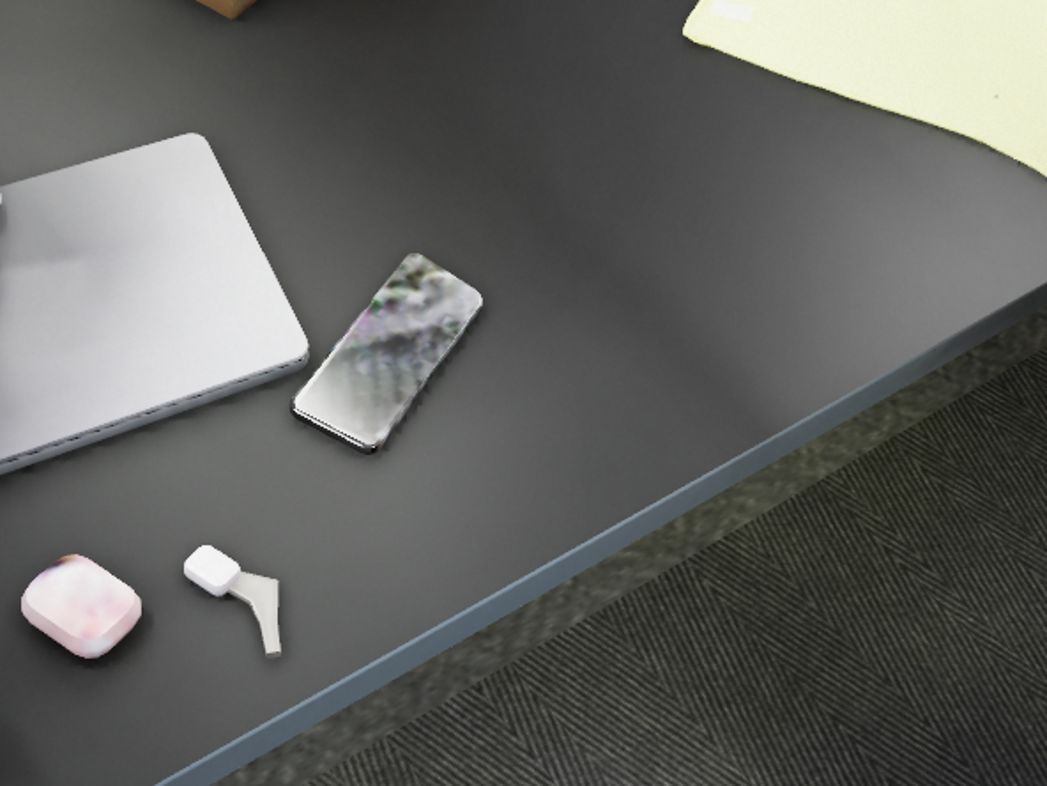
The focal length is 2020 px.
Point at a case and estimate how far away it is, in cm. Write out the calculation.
Position in the image: (61, 608)
Opposite edges: (39, 576), (123, 635)
Size in the image = sqrt((123 - 39)**2 + (635 - 576)**2) = 103 px
Actual size ~ 5.9 cm
Depth = focal length * actual size / size in the image = 2020 * 5.9 / 103 = 115.7 cm
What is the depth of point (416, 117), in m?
1.437
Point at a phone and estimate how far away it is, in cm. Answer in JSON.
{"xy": [412, 326], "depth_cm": 129.5}
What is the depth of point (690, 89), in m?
1.492
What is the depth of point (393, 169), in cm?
140.0
